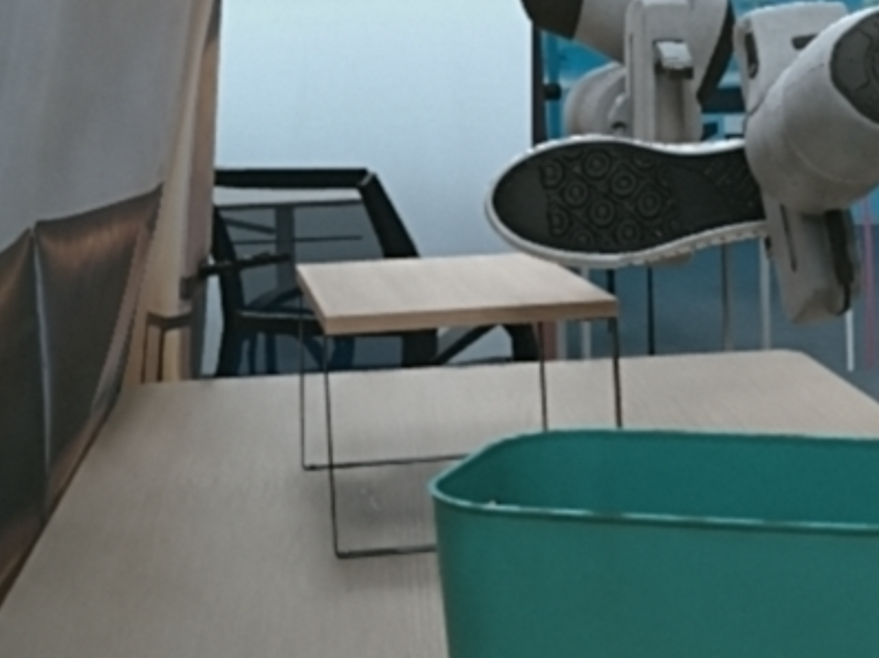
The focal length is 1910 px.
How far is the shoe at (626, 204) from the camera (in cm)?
126.3
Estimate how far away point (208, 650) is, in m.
1.094
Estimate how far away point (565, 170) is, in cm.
124.6
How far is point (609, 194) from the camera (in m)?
1.240
